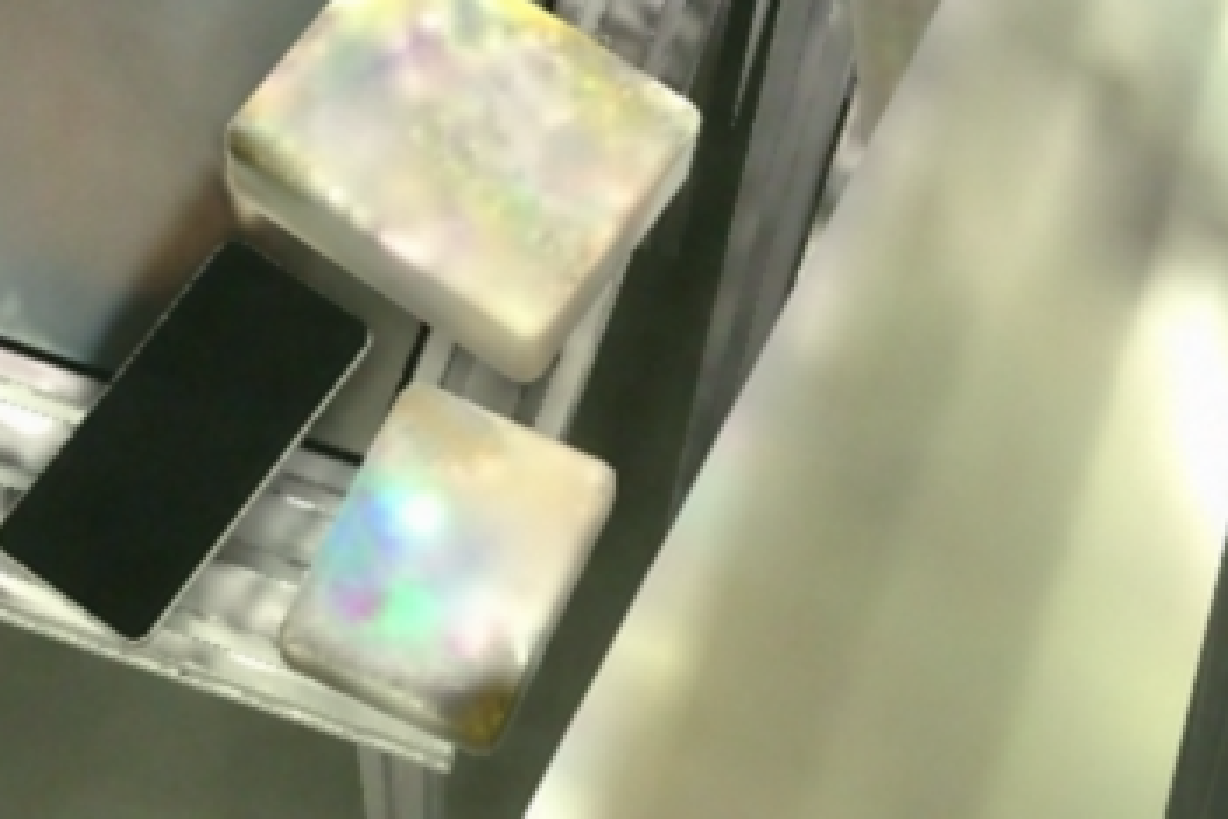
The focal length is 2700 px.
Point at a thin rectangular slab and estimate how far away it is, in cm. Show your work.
Pixel: (152, 530)
Edges: (63, 599), (303, 280)
Apparent size = √((303 − 63)² + (599 − 280)²) = 399 px
True size ≈ 14.5 cm
Distance = focal length × true size / apparent size = 2700 × 14.5 / 399 = 98.1 cm
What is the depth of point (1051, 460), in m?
0.594
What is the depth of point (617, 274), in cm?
102.6
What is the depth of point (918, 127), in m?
0.599
